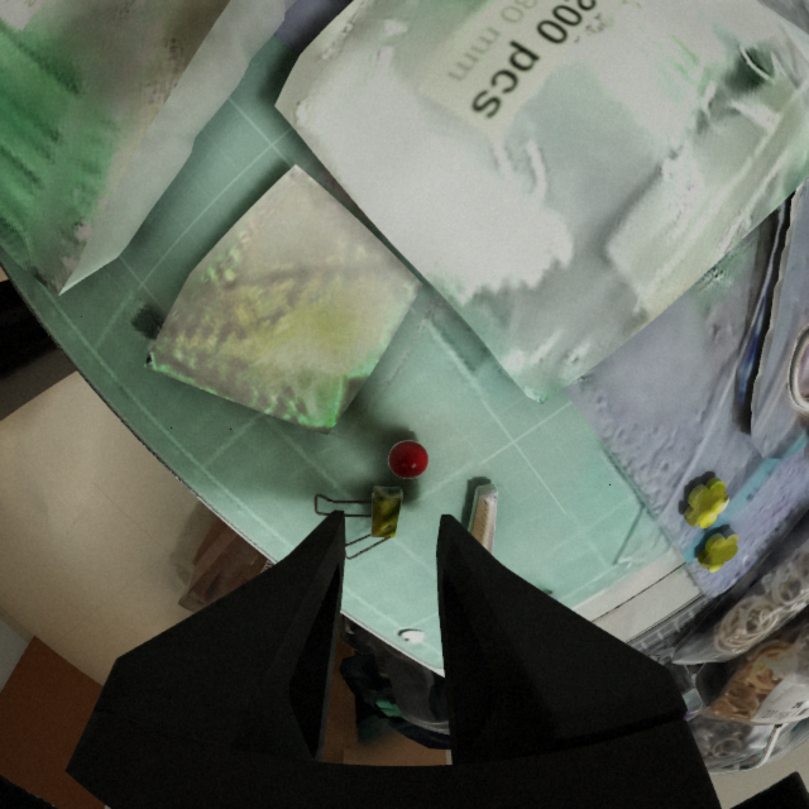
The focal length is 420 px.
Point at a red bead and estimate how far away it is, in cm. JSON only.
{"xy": [400, 460], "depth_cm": 10.6}
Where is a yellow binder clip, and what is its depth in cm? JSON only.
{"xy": [384, 503], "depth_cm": 11.5}
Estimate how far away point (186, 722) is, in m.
0.03
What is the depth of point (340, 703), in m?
0.79
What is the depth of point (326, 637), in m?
0.09
